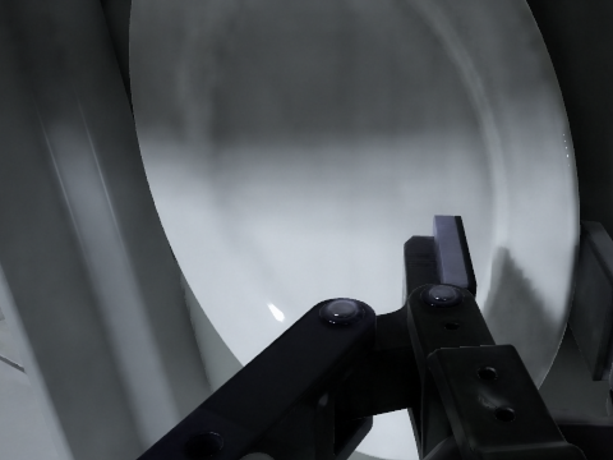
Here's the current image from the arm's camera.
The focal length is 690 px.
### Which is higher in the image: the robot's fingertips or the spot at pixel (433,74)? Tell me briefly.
The spot at pixel (433,74) is higher in the image.

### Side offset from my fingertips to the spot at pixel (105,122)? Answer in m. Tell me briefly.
0.151 meters left, roughly.

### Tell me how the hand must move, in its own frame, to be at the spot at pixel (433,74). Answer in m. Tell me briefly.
Approximately 0.018 meters left, 0.036 meters up and 0.032 meters forward.

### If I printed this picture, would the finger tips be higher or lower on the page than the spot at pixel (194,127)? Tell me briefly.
The finger tips are lower in the picture.

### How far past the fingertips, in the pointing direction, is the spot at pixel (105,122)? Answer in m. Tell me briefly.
The spot at pixel (105,122): 0.145 meters.

